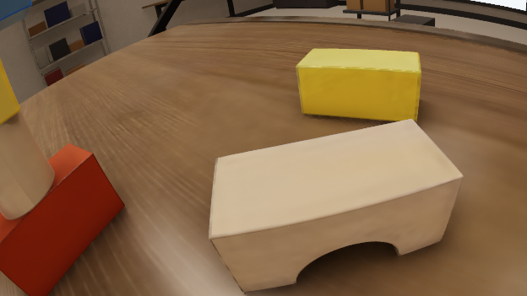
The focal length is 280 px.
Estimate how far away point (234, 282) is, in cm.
7.4
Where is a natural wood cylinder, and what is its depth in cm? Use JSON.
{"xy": [15, 190], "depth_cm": 5.6}
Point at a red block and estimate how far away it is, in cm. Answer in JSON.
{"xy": [22, 240], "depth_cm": 5.7}
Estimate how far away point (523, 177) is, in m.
0.09
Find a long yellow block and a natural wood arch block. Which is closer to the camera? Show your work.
Long yellow block: at (351, 90), depth ≈ 13.3 cm
Natural wood arch block: at (259, 223), depth ≈ 5.7 cm
Compare the depths: 5.7 < 13.3
Closer to the camera: natural wood arch block
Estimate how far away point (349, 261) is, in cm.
7.7
